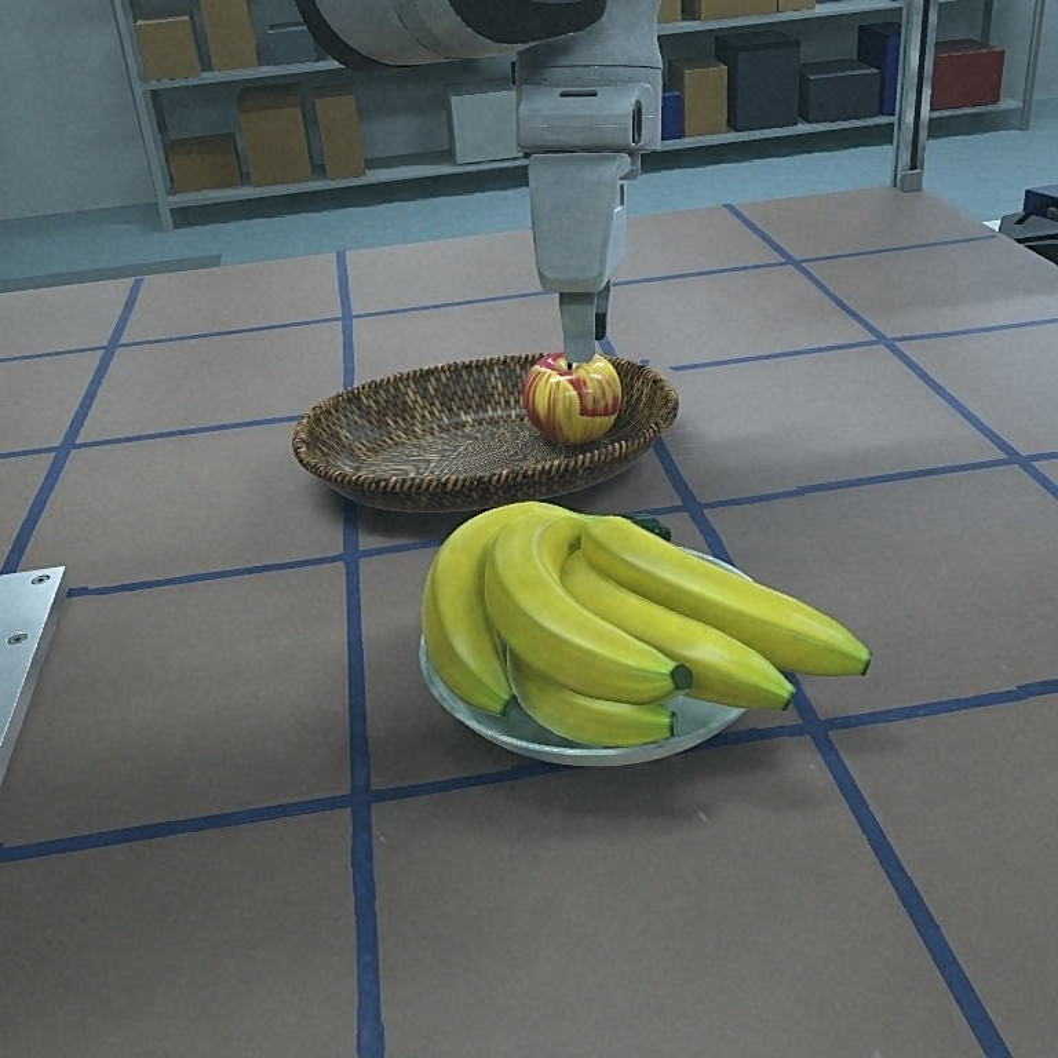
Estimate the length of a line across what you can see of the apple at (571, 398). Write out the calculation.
Real span ≈ 7.5 cm
Edges: (522, 394), (619, 402)
Span in pixels = √((619 − 522)² + (402 − 394)²) = 97 px
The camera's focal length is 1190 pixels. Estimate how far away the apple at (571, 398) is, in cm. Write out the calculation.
Depth = focal length × real span / span in pixels = 1190 × 7.5 / 97 = 92.0 cm
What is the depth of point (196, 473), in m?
0.944
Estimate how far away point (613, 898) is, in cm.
53.5
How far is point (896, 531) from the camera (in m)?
0.787
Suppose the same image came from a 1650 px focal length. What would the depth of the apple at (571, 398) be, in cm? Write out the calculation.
Depth = focal length × real span / span in pixels = 1650 × 7.5 / 97 = 127.6 cm
